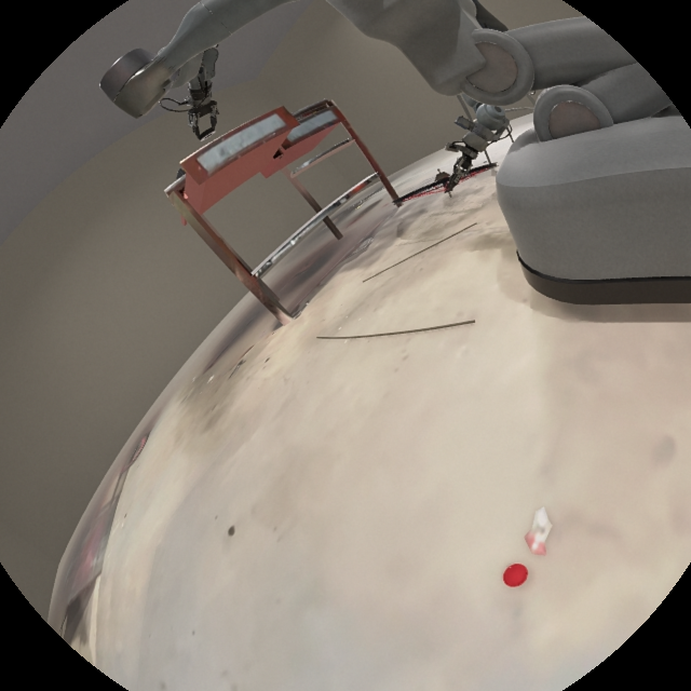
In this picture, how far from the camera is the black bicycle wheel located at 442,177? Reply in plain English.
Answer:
Estimated at 115.2cm.
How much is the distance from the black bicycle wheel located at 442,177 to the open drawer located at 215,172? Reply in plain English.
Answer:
That's roughly 102.4cm.
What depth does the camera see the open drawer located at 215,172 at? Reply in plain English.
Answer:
The depth is 78.1cm.
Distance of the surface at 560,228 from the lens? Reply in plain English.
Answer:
About 27.5cm from the camera.
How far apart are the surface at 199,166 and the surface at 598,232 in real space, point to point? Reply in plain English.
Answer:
Roughly 108.8cm.
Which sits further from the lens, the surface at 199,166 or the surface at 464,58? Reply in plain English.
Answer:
The surface at 199,166 is the farther one.
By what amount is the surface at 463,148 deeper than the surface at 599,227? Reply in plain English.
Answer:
by 44.6cm
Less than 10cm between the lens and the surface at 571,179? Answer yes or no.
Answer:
no
